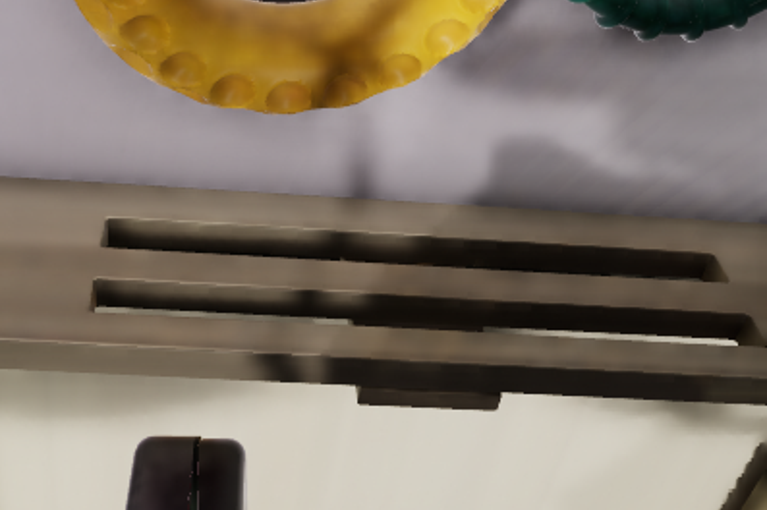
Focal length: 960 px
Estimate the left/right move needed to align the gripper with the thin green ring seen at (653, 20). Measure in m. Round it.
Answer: 0.09 m to the right
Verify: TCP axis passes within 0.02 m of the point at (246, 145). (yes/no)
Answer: no
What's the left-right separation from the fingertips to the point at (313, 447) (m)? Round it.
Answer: 0.02 m to the right
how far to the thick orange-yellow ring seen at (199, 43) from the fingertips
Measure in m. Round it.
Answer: 0.09 m
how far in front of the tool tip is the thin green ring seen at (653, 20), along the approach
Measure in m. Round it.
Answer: 0.11 m
